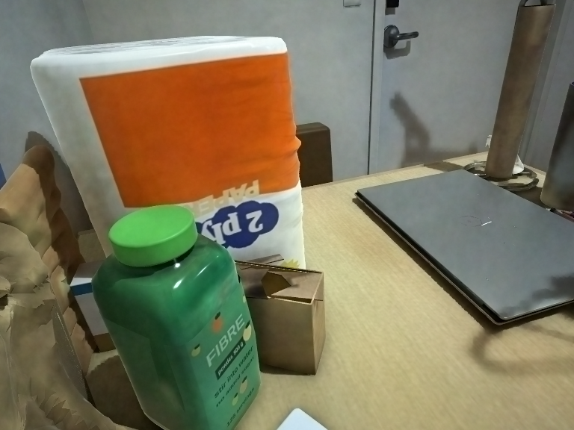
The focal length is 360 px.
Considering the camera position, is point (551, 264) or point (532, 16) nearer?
point (551, 264)

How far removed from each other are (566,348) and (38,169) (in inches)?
20.46

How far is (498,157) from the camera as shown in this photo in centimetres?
67.0

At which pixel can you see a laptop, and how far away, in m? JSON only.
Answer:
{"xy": [448, 224], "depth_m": 0.533}

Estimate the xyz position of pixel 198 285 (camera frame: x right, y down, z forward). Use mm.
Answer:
(-57, 46, 233)

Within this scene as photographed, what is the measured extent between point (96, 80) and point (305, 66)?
121.8 cm

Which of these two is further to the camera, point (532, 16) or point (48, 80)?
point (532, 16)

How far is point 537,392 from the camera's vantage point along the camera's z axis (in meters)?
0.318

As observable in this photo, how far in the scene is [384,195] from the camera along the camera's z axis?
0.630 metres

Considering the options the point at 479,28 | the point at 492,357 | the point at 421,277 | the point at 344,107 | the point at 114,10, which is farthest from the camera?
the point at 479,28

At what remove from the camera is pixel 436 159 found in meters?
1.870

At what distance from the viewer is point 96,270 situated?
368 millimetres

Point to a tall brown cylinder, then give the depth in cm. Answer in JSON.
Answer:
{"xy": [532, 22], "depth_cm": 55.7}

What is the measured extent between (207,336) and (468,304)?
0.315m

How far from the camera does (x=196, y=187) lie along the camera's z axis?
1.097 feet

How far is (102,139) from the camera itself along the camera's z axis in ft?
0.931

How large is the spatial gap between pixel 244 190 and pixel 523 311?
31.5 centimetres

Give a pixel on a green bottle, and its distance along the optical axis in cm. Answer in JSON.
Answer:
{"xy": [182, 343], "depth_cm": 23.0}

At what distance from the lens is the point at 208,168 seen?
33.5cm

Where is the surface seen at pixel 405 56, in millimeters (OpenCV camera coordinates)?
(517, -693, 1570)
